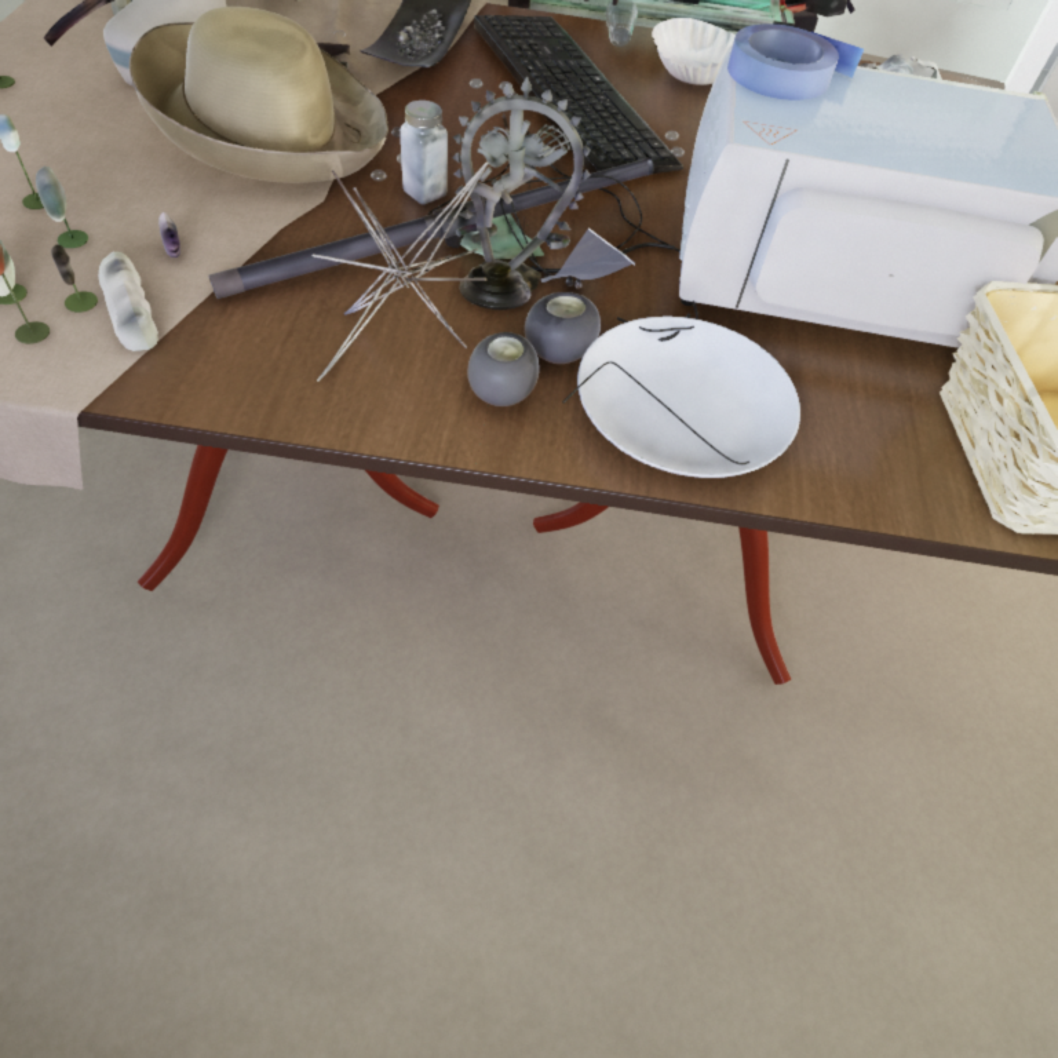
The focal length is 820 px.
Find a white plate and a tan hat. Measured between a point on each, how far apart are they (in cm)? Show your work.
White plate: pixel (635, 383), depth: about 85.5 cm
Tan hat: pixel (219, 92), depth: about 95.0 cm
Difference in the image plane: about 58.5 cm
Depth difference = 95.0 - 85.5 = 9.5 cm
Straight-line distance = sqrt(difference in the image plane^2 + depth difference^2) = sqrt(58.5^2 + 9.5^2) = 59.3 cm
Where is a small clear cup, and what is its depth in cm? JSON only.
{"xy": [621, 24], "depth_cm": 129.1}
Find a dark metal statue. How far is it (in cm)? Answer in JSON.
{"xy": [495, 295], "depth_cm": 90.7}
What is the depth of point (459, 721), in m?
1.435
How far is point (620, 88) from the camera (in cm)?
124.0
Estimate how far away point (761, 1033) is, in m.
1.193
